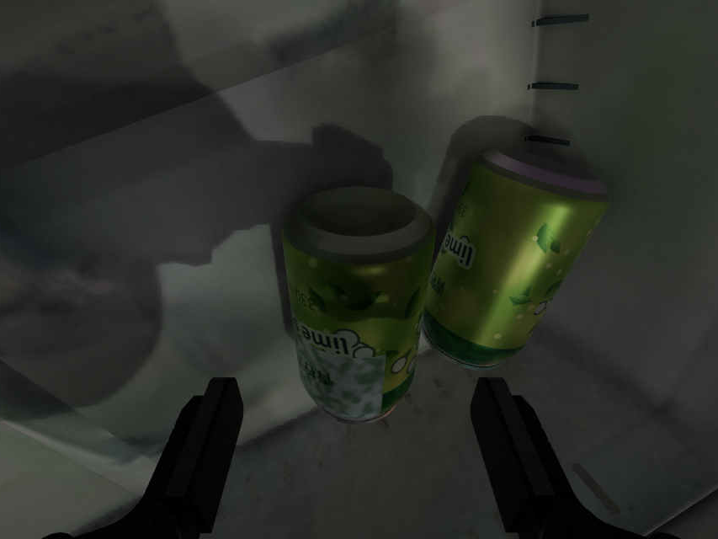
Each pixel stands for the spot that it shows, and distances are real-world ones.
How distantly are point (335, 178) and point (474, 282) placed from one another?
0.286 ft

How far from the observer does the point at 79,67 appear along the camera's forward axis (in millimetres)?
113

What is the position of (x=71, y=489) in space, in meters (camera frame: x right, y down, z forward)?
(-0.180, 0.138, 0.218)

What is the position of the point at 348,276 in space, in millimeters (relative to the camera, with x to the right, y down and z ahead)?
(-4, 3, 129)

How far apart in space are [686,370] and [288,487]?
0.256 metres

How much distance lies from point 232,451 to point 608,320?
236 millimetres

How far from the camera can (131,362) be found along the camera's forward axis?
0.186 meters

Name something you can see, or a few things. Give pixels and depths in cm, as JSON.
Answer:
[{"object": "green drink can", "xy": [372, 266], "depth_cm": 12.7}]

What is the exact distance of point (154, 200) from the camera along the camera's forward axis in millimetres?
148

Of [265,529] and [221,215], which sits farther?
[265,529]

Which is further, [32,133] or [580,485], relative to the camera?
[580,485]

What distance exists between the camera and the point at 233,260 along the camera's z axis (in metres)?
0.177

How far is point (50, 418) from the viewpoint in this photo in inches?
7.20

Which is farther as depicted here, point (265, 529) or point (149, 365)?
point (265, 529)

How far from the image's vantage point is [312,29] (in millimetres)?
134

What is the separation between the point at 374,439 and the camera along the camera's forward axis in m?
0.251

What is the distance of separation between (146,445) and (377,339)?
0.594 feet

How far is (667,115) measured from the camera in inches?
6.00
